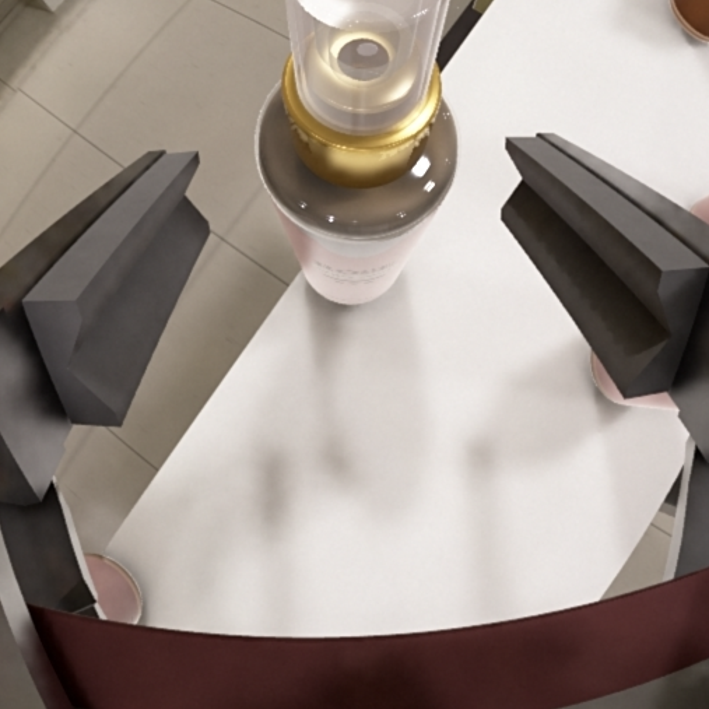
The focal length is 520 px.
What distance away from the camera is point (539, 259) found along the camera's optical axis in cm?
9.1

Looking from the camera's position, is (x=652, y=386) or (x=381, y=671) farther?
(x=652, y=386)

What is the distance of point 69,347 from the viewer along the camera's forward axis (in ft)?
0.180

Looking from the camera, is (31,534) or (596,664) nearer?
(596,664)

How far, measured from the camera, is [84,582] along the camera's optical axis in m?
0.047

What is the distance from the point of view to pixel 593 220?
6.7cm

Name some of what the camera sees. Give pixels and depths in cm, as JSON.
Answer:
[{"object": "pink spray bottle", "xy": [360, 209], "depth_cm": 9.2}]

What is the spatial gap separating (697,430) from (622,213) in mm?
31

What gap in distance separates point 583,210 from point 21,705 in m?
0.080

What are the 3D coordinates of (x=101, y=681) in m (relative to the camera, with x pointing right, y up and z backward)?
(-0.011, -0.016, -0.020)

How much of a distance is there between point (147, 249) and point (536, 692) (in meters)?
0.084

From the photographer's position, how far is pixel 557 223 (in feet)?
0.292

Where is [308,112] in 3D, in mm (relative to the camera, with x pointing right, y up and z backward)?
(-7, 37, -73)

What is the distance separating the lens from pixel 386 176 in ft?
0.284

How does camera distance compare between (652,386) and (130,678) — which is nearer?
(130,678)

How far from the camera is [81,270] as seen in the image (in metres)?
0.057

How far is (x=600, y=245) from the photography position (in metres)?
0.070

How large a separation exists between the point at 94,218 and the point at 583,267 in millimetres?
77
